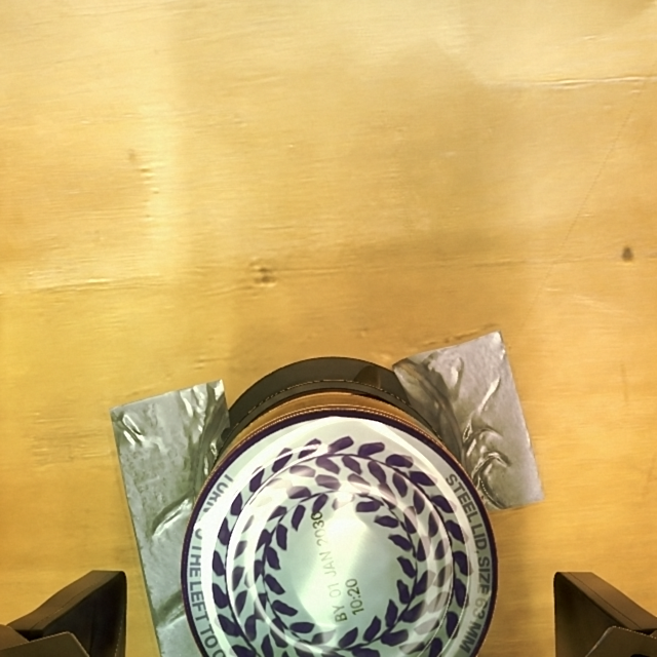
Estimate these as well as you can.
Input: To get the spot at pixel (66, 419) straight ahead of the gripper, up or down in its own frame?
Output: In gripper coordinates, the vertical direction toward the spot at pixel (66, 419) is up.
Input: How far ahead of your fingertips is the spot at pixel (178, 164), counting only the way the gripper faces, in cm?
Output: About 12.1 cm along the axis.
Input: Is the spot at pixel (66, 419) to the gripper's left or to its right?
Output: Confirmed: left.
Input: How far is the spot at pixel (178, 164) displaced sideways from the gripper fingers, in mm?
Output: About 67 mm to the left, I think.
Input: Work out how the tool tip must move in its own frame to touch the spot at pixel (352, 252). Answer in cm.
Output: Move the gripper 0.8 cm to the right, 10.7 cm up and 12.2 cm forward.
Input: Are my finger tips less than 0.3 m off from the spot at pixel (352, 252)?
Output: Yes.
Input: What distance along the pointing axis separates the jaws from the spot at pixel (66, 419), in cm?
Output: Looks like 12.3 cm.
